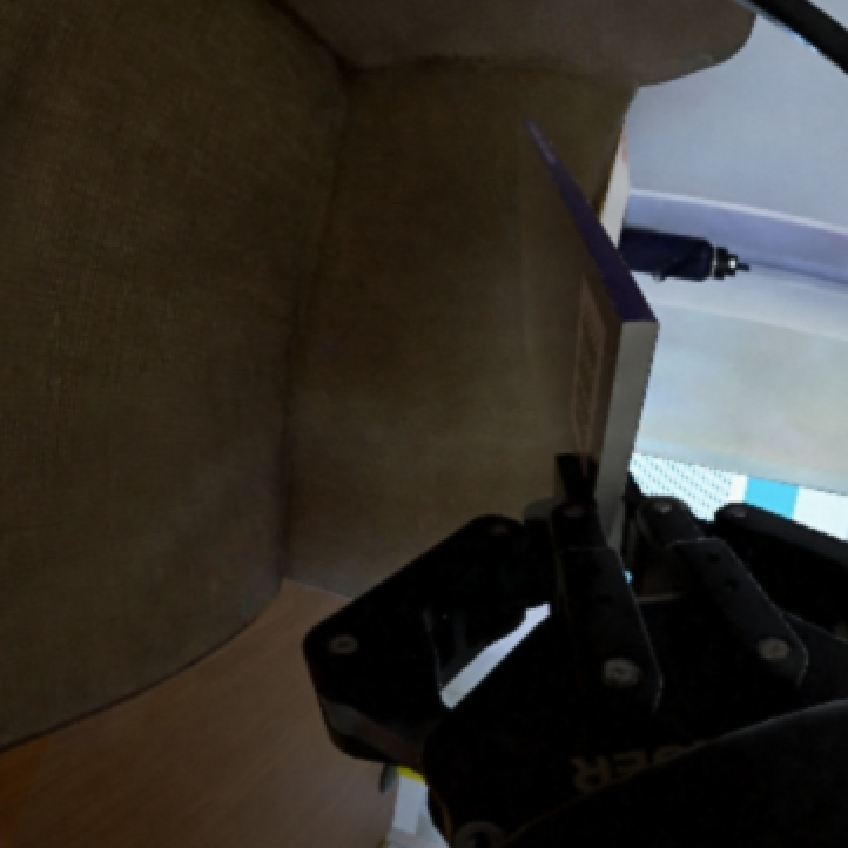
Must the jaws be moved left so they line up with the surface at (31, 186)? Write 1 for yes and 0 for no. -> 1
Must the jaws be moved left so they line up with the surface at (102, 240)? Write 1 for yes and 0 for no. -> 1
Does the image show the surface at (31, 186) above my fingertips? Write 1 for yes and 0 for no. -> 1.
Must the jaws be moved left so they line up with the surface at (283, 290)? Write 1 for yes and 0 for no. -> 1
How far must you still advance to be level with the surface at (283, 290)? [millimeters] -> 321 mm.
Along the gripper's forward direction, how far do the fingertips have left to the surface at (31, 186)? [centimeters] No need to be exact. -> 8 cm.
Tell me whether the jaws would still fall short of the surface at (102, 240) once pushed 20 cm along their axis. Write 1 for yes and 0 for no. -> 0
